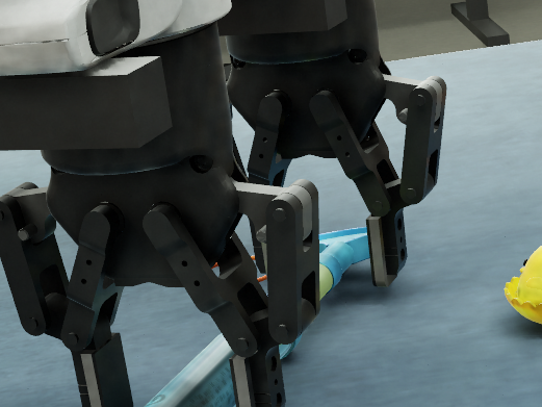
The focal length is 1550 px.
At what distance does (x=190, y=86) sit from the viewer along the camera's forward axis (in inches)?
22.50

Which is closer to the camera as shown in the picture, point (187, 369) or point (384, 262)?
point (187, 369)

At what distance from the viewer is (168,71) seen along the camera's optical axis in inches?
22.22

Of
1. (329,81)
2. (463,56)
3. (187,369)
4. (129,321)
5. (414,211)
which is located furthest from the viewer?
(463,56)

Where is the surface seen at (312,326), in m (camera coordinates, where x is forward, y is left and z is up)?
(0.766, -0.021, -0.061)

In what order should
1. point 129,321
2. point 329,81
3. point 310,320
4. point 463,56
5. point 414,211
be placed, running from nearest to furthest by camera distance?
point 310,320 → point 329,81 → point 129,321 → point 414,211 → point 463,56

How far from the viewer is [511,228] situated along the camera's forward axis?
34.08 inches

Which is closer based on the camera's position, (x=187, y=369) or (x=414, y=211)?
(x=187, y=369)

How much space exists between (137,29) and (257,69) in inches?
9.22

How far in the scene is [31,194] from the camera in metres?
0.63

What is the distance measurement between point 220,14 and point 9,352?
0.29 m

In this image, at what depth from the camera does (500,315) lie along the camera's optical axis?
2.443 feet

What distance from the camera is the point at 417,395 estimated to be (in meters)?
0.67

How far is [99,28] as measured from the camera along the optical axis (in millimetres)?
516

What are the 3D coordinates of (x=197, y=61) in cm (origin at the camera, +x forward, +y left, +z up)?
(57.3, 2.7, 5.2)

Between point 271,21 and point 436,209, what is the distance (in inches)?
10.58

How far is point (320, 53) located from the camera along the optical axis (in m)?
0.73

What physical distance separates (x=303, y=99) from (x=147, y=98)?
249 millimetres

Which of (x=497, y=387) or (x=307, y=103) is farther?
(x=307, y=103)

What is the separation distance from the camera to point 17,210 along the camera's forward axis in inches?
24.79

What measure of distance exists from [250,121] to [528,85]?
0.45 meters

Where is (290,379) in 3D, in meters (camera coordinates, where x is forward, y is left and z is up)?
(0.707, -0.009, -0.080)

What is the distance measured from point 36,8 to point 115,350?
0.19 meters
